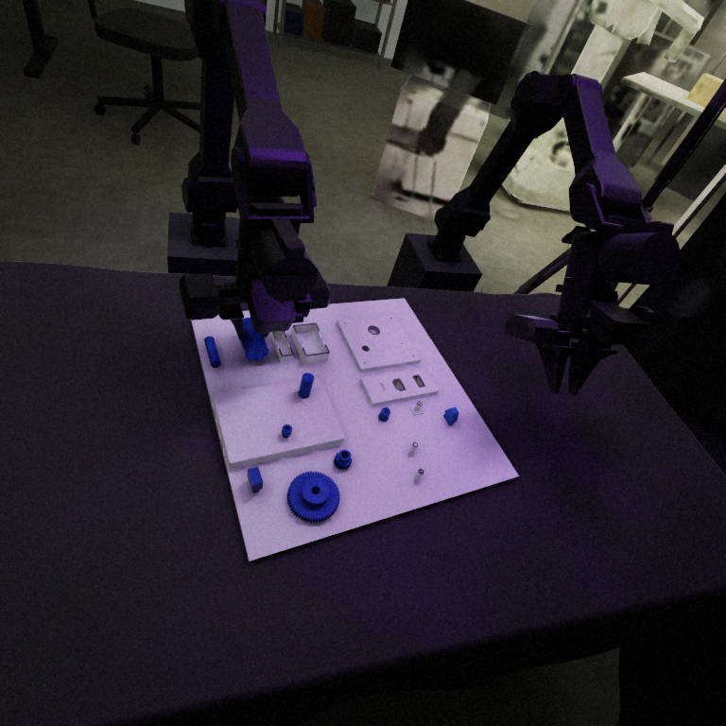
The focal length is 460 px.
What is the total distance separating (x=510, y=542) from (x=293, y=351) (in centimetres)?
40.3

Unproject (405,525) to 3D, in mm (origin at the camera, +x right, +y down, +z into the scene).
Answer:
(52, 200, 563)

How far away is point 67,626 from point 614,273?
0.668m

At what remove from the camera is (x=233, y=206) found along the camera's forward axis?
2.652ft

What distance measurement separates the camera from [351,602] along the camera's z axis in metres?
0.488

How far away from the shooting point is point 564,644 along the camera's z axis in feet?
2.053

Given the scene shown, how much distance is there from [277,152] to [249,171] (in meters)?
0.034

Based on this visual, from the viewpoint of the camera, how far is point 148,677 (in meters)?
0.404

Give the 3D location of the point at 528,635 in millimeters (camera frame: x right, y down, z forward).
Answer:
(186, 306, 512)

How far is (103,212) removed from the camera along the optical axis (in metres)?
2.004

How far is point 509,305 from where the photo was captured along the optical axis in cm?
94.8

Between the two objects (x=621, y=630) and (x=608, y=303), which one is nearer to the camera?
(x=608, y=303)

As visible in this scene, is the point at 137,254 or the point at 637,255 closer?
the point at 637,255

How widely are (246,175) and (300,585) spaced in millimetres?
429

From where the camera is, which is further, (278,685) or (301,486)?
(301,486)

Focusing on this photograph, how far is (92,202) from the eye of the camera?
6.656 feet

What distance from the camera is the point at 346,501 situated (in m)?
0.557
